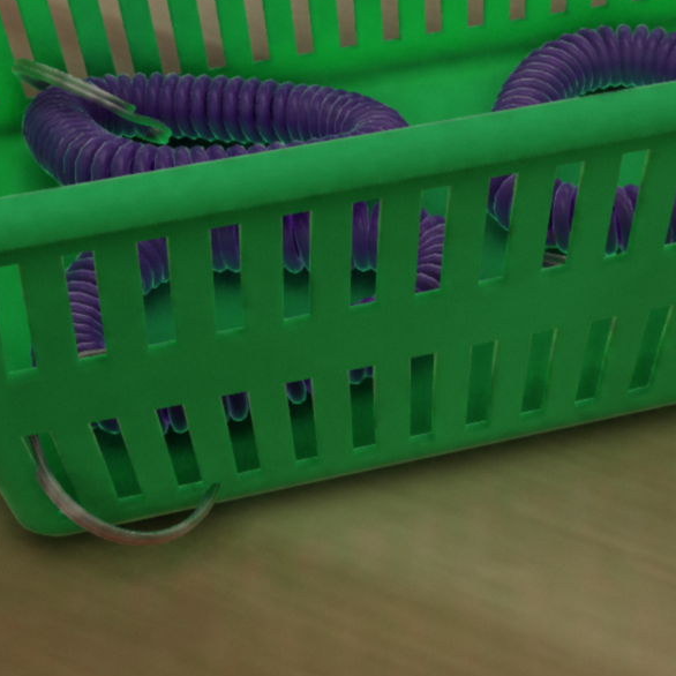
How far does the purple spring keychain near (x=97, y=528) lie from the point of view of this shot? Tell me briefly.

The camera is separated from the purple spring keychain near (x=97, y=528) by 8.0in.

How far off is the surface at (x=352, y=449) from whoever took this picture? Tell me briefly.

The distance from the camera to the surface at (x=352, y=449) is 8.5in.

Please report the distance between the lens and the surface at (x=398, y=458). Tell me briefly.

Looking through the camera, the surface at (x=398, y=458) is about 8.6in away.

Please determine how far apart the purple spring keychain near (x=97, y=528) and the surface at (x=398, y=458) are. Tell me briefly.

As the crow flies, the purple spring keychain near (x=97, y=528) to the surface at (x=398, y=458) is 1.5in.

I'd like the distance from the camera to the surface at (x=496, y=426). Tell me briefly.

The distance from the camera to the surface at (x=496, y=426) is 8.7in.

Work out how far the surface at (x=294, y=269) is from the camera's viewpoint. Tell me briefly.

From where the picture was taken, the surface at (x=294, y=269) is about 9.5in away.

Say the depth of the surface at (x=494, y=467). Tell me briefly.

Looking through the camera, the surface at (x=494, y=467) is about 8.8in away.

